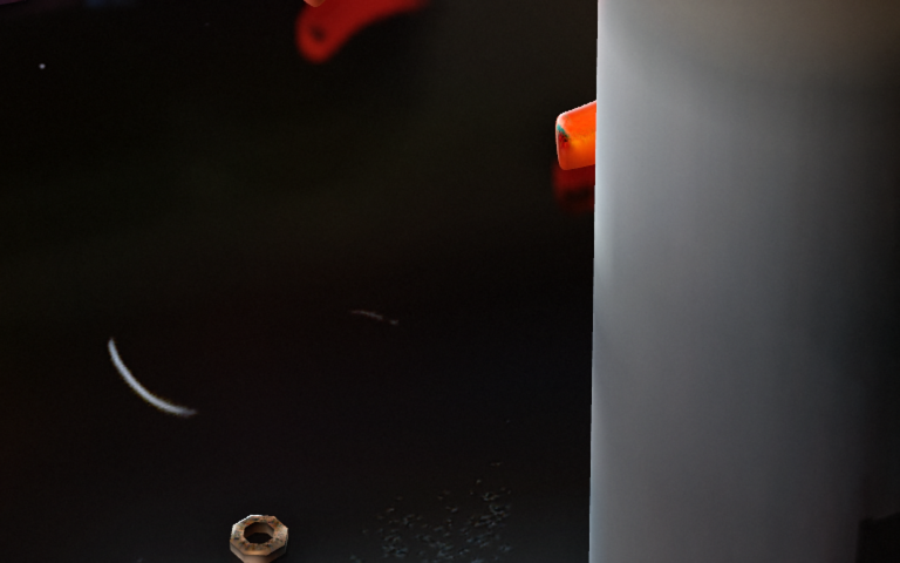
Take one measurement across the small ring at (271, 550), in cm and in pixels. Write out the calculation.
Actual size ≈ 1.1 cm
Edge pixels: (231, 538), (287, 538)
Size in the image = 287 − 231 = 56 px
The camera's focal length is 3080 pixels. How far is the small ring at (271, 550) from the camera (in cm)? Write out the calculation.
Distance from the camera = focal length × actual size ÷ size in the image = 3080 × 1.1 ÷ 56 = 60.5 cm
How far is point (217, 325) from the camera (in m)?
0.669
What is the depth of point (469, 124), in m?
0.722
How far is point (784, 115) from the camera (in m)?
0.452
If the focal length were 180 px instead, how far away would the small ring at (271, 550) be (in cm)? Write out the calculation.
Distance from the camera = focal length × actual size ÷ size in the image = 180 × 1.1 ÷ 56 = 3.5 cm
